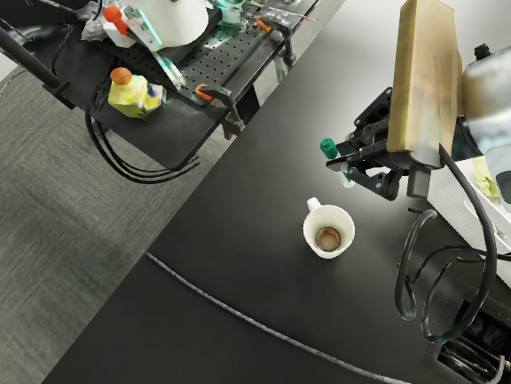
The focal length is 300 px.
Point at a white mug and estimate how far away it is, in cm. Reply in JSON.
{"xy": [338, 215], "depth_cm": 52.4}
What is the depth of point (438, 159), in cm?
19.3
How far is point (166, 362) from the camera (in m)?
0.548
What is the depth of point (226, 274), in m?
0.593
